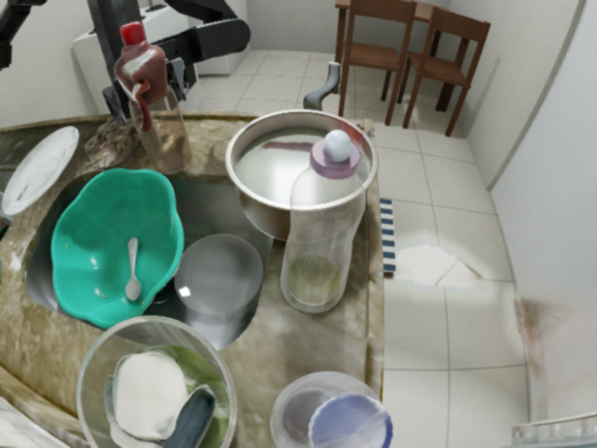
the translucent white plate at (47, 166) z distance from camera - 411 mm
range to the clear bottle at (307, 273) - 247 mm
the green bowl at (75, 248) depth (from camera) - 437 mm
